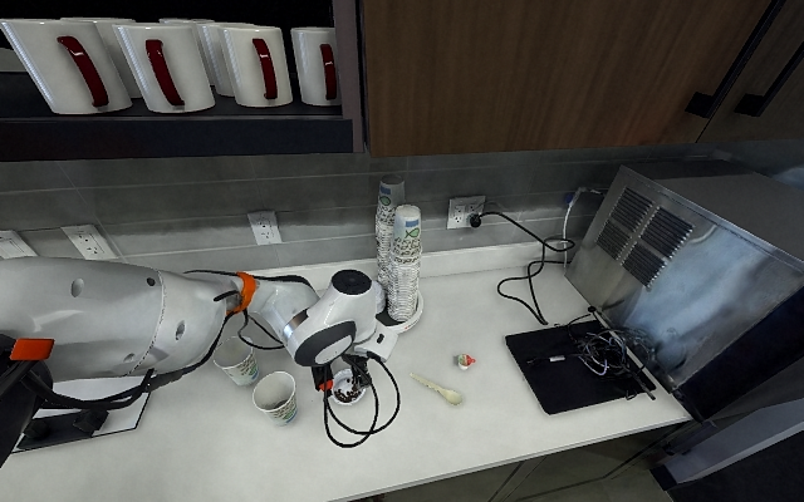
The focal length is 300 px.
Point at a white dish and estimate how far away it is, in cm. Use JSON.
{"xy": [342, 382], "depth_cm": 79.7}
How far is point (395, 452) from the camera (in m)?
0.678
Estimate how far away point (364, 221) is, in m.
0.932
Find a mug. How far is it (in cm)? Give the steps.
Position in the image: (82, 68)
Edge pixels: (35, 82), (102, 40)
Span in pixels = sqrt((102 - 35)^2 + (82 - 40)^2) = 79 px
Real span: about 9.0 cm
Distance = focal length * real span / span in pixels = 300 * 9.0 / 79 = 34.2 cm
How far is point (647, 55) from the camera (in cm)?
43.8
